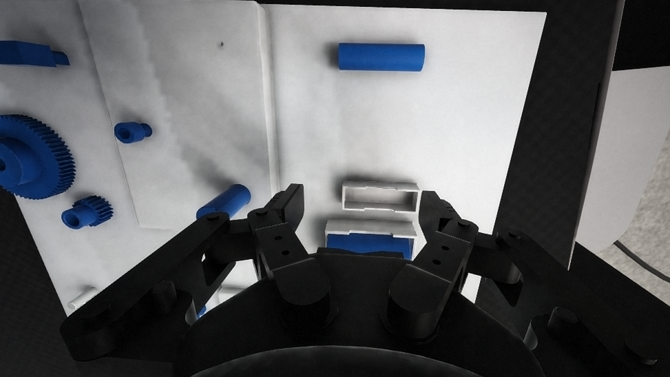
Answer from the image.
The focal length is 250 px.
The lateral correction needed for the spot at (x=40, y=355) is to the left.
The arm brings its fingertips to the thin blue cylinder seen at (x=347, y=56) by translating the gripper 0.4 inches to the left, 3.3 inches up and 0.7 inches forward.
The lateral move that lines the hand up with the spot at (x=293, y=82) is 1.8 inches to the left.
Getting the TCP in line with the spot at (x=581, y=177) takes 6.3 inches to the right and 0.2 inches up.
The axial distance from the jaws to the spot at (x=293, y=82) is 1.3 inches.
For the fingertips to be even with the spot at (x=40, y=355), the arm must advance 1.2 inches.
